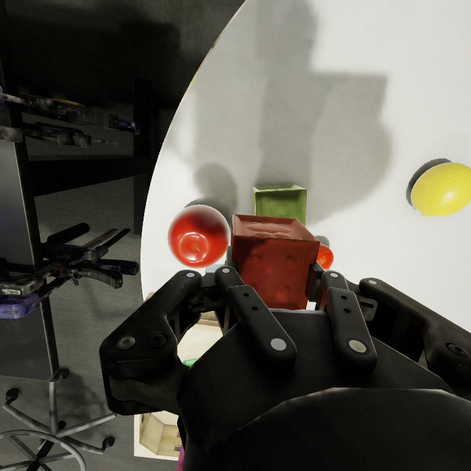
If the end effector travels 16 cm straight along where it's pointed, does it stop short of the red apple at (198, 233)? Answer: No
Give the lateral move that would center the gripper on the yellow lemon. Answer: Right: 20.4 cm
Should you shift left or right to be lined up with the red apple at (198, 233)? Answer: Left
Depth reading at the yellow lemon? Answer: 23.9 cm
